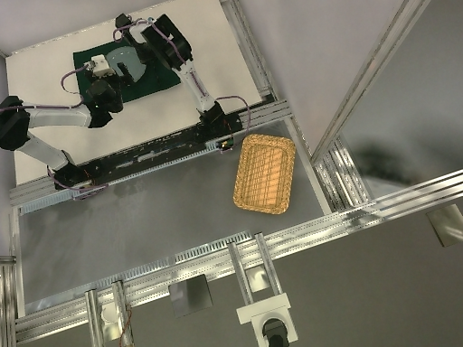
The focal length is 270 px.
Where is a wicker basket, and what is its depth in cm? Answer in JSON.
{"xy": [267, 189], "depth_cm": 105.6}
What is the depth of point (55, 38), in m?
1.399
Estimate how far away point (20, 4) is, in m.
1.217
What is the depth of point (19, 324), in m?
1.000
